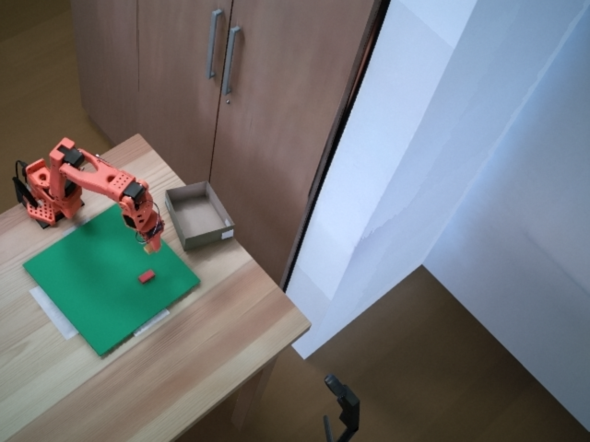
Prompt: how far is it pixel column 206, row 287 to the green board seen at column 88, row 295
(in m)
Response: approximately 0.24m

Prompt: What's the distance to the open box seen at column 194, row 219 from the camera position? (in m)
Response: approximately 1.75m

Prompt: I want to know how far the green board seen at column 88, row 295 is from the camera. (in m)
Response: approximately 1.62m

